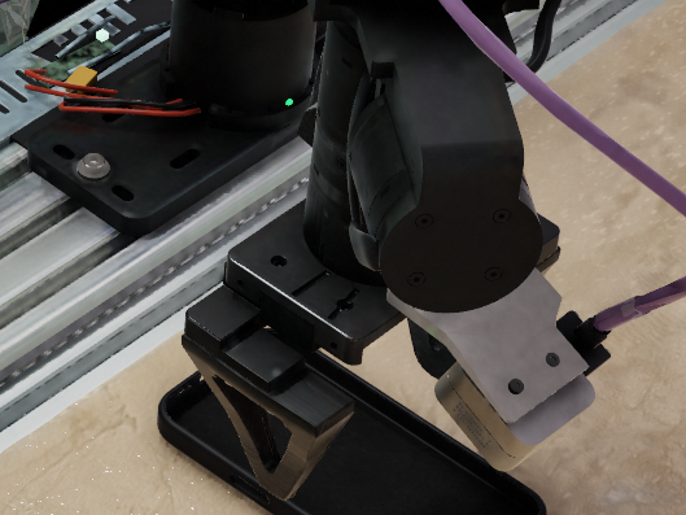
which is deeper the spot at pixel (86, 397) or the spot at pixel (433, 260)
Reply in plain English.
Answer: The spot at pixel (86, 397), I'd say.
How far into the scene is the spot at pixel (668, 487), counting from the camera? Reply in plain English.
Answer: The spot at pixel (668, 487) sits about 157cm away.
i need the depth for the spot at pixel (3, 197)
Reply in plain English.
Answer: Maybe 166cm.
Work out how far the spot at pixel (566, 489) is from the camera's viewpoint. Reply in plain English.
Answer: Its depth is about 156cm.
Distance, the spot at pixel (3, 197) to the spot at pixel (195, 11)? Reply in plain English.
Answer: Somewhere around 11cm.
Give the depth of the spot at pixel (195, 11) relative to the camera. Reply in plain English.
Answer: Somewhere near 166cm.
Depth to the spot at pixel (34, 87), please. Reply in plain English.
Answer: Depth: 171cm.
